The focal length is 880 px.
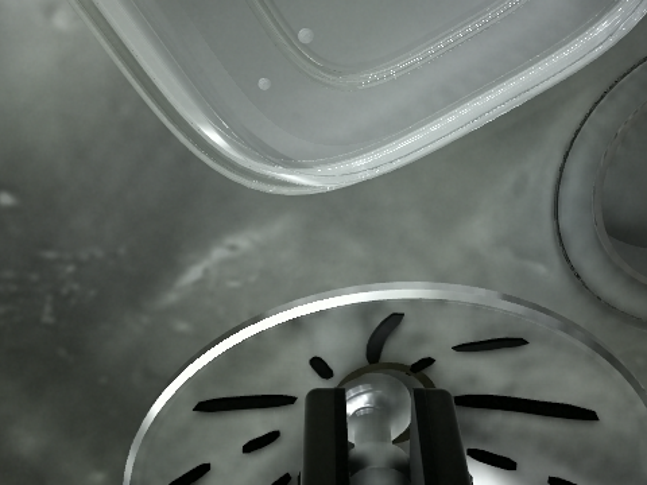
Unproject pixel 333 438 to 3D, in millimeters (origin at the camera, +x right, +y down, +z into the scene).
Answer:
(1, 28, 124)

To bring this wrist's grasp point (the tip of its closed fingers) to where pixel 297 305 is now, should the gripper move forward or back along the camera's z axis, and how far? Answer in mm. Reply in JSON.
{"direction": "back", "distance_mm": 26}

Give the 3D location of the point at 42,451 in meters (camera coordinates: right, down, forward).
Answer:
(-0.099, 0.074, 0.312)

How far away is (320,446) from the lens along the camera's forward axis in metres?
0.122

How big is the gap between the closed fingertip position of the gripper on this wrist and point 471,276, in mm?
173

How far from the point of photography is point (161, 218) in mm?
283

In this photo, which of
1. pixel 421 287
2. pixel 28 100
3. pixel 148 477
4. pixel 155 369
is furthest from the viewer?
pixel 155 369

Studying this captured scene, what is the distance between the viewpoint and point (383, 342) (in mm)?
145

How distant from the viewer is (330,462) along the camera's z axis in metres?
0.119

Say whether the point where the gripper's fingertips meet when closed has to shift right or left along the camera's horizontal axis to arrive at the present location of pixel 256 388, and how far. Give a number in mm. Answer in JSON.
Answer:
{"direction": "left", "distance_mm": 19}

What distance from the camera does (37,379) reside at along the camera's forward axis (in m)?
0.307

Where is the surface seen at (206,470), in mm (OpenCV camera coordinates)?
(-19, 38, 145)

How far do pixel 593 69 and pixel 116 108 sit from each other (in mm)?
148

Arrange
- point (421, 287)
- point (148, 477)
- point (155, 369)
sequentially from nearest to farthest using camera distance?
point (421, 287) → point (148, 477) → point (155, 369)

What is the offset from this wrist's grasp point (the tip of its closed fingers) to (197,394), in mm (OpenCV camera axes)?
(-27, -10, -12)

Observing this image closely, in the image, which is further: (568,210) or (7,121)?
(568,210)

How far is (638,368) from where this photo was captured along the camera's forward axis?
33.0 cm

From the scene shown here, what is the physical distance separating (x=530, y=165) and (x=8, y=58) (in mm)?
165

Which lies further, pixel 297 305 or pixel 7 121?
pixel 7 121

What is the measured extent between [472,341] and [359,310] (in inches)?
0.93

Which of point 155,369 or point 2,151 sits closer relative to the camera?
point 2,151

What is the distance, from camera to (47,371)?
0.306 meters

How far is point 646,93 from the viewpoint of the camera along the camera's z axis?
0.923ft

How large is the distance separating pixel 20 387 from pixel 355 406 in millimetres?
189

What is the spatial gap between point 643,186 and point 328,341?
0.235m

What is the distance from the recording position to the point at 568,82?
276mm

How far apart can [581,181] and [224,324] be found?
0.131 m
